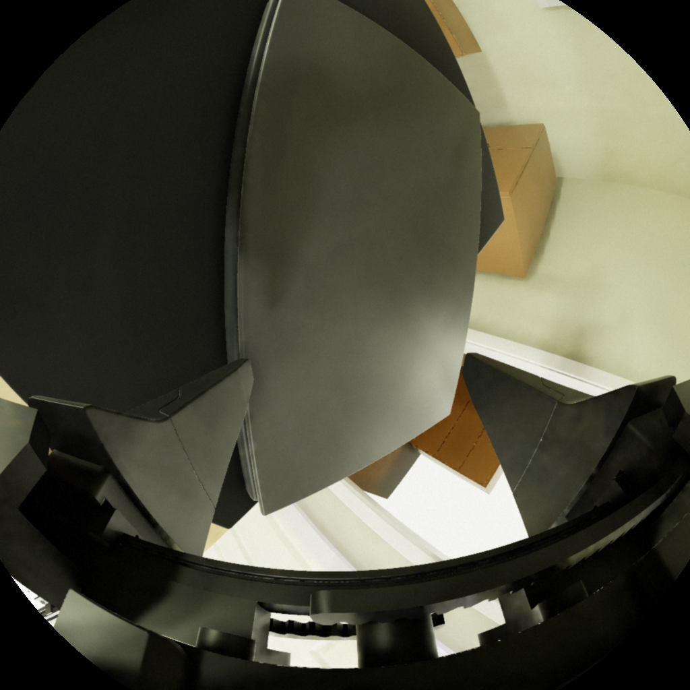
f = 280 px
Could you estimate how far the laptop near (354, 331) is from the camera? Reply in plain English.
In this image, the depth of the laptop near (354, 331) is roughly 6.4 inches.
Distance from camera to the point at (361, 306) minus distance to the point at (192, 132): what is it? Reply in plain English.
Relative to the camera, the point at (361, 306) is deeper than the point at (192, 132) by 2.6 inches.
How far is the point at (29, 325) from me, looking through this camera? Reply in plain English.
The distance from the camera to the point at (29, 325) comes out to 2.8 inches.
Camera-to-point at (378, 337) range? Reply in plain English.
The point at (378, 337) is at a depth of 7.0 inches.
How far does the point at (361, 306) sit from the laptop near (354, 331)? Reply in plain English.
The Euclidean distance from the laptop near (354, 331) to the point at (361, 306) measures 0.6 inches.
